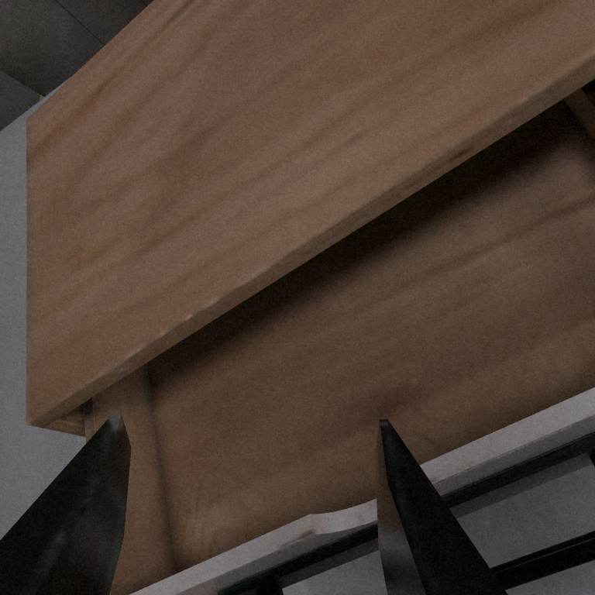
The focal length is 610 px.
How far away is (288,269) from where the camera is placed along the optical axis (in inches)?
11.02

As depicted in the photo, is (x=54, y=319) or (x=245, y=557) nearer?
(x=245, y=557)

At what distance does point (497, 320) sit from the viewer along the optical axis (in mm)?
286

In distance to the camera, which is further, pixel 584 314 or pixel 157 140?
pixel 157 140

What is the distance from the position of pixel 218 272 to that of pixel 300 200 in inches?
2.07

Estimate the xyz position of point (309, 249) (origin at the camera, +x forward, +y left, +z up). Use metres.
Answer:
(0.271, -0.005, 0.021)

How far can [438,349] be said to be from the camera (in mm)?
297

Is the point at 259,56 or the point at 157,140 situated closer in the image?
the point at 259,56

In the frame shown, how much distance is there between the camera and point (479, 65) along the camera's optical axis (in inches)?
9.77

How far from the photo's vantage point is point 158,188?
13.59 inches

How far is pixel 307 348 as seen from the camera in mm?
341

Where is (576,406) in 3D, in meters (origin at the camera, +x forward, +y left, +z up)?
(0.198, -0.090, -0.035)

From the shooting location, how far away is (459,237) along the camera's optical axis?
311mm

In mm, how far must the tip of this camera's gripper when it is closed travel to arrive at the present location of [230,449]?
245

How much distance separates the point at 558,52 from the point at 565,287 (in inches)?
3.94

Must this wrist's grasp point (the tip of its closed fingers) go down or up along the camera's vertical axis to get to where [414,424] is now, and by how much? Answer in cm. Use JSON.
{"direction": "down", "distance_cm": 3.4}

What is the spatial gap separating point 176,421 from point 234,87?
200 millimetres

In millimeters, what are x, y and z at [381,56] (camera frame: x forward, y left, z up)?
(282, -39, 111)

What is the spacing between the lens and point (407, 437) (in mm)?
291

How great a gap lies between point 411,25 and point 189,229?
14.4cm

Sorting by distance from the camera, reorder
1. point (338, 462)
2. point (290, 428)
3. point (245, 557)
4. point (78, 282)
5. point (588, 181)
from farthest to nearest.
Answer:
point (78, 282)
point (290, 428)
point (338, 462)
point (588, 181)
point (245, 557)

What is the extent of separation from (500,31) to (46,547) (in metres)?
0.247

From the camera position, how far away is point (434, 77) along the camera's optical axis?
0.851ft

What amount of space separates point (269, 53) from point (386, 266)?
0.430ft

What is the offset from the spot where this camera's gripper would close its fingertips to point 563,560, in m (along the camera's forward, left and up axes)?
(0.101, -0.101, -0.066)

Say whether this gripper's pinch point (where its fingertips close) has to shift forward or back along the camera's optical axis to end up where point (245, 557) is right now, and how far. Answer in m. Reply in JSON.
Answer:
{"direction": "forward", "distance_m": 0.136}

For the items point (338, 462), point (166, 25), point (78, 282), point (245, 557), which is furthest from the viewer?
point (166, 25)
